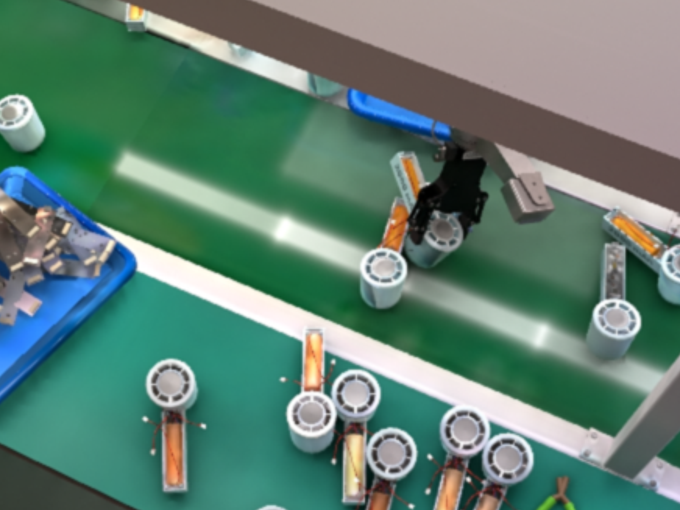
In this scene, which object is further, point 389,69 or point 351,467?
point 351,467

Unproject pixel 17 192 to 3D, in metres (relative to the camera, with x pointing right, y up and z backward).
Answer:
(-0.429, 0.083, -1.496)

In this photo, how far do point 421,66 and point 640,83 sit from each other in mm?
95

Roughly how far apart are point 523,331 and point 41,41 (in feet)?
2.646

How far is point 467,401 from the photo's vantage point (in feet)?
4.565

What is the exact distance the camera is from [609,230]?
1487 millimetres

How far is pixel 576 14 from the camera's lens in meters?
0.509

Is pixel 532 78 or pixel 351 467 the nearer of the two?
pixel 532 78

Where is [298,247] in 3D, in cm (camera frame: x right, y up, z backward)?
(-5.5, 1.0, -148.9)

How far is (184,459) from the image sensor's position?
133.0 cm

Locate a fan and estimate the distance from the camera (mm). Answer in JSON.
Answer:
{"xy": [616, 317], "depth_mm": 1378}

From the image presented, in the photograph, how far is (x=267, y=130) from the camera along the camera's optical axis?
1569mm

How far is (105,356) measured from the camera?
141.7 cm

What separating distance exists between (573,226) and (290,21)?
1.046m

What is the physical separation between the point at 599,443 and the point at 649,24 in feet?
3.073

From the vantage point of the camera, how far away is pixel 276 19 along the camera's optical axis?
0.517m

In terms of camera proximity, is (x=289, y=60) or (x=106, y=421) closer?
(x=289, y=60)

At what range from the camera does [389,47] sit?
0.501 meters
